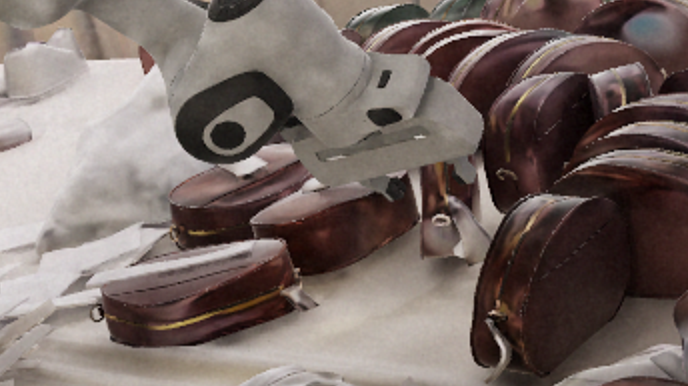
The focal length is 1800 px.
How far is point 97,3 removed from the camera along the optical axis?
5.481 feet

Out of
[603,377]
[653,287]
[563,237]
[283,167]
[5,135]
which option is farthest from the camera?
[5,135]

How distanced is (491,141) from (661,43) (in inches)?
20.76

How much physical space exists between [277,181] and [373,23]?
58.3 cm

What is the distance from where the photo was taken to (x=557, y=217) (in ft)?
5.94

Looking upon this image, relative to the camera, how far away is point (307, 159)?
1773mm

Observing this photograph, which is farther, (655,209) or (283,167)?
(283,167)

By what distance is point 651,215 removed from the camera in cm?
191.1

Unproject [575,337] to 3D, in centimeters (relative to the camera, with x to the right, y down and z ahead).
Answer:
(23.7, 14.8, 184.1)

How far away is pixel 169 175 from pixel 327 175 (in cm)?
81.8

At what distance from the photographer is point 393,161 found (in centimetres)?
172.9

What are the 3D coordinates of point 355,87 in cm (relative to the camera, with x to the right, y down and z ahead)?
(1.0, -9.7, 165.4)

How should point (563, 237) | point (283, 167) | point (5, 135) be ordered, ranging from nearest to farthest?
point (563, 237), point (283, 167), point (5, 135)

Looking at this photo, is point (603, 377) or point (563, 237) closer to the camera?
point (603, 377)

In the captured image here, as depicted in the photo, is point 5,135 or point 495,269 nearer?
point 495,269

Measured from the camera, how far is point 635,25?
104.86 inches

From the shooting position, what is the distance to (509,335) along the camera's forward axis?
1.77m

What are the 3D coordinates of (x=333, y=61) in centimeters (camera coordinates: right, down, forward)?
(-1.0, -12.0, 164.0)

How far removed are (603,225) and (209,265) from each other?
50.3 cm

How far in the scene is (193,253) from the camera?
7.182 ft

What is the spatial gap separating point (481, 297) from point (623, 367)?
0.545ft

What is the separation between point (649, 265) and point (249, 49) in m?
0.56

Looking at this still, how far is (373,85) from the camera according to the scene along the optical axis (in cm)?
165.9
